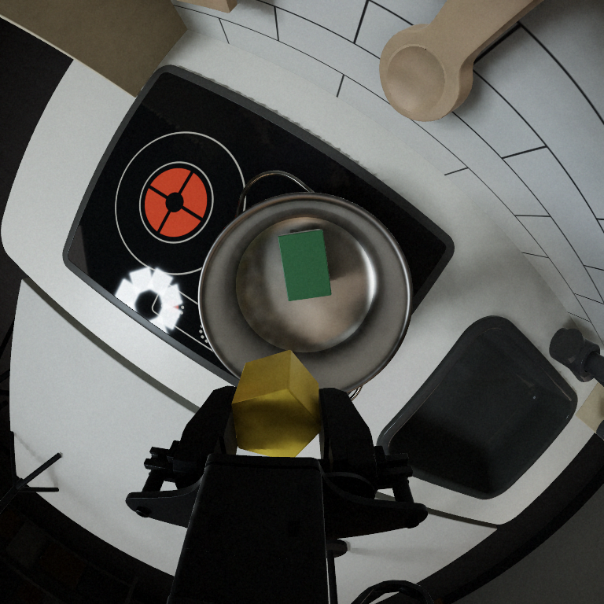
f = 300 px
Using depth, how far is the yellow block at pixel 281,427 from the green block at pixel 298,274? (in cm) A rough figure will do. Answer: roughly 9 cm
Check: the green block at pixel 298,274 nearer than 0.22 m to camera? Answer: Yes.
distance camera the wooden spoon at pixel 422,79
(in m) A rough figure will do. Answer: It's 0.08 m away.
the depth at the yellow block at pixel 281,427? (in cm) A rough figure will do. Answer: That's 12 cm.
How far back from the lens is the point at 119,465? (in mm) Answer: Roughly 414 mm from the viewpoint.
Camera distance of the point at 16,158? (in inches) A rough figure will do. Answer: Close to 26 in.
